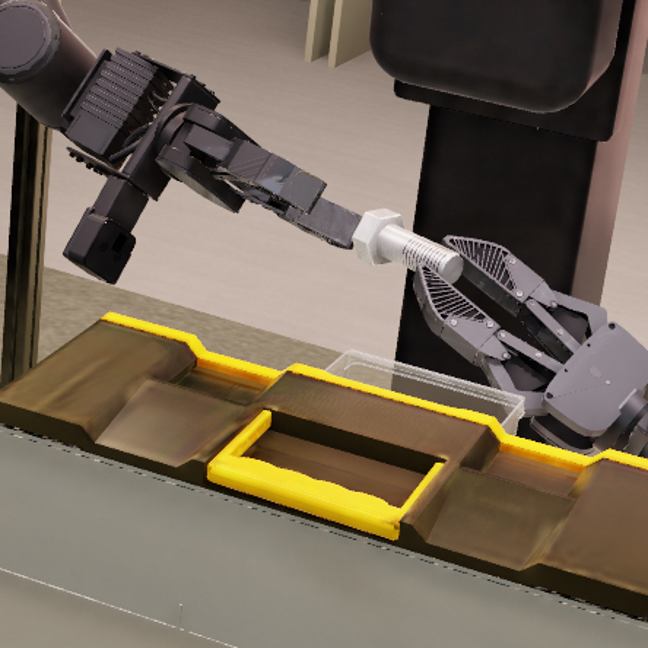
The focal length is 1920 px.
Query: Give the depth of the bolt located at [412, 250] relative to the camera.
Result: 1319 mm
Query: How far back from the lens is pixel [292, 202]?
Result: 1354 mm
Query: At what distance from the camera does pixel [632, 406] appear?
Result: 1260 mm
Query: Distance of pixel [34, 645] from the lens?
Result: 1108 mm
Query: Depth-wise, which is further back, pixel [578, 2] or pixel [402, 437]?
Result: pixel [578, 2]
